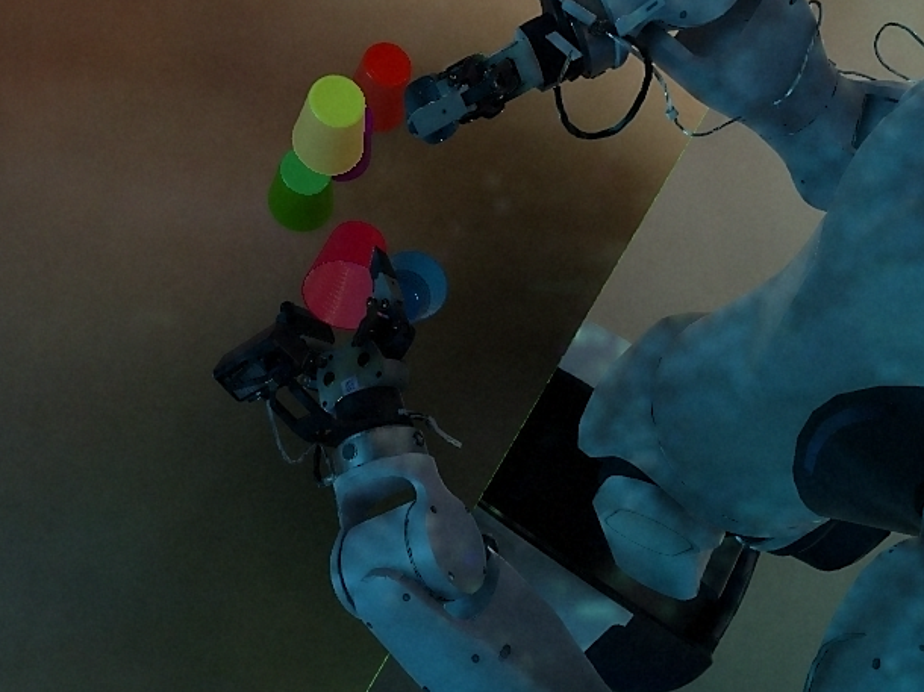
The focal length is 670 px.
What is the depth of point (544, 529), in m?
1.42
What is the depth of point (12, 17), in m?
0.76
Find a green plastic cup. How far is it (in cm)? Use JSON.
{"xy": [305, 209], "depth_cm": 74.3}
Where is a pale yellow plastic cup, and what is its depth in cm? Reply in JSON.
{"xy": [321, 120], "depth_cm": 64.2}
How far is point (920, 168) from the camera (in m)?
0.34
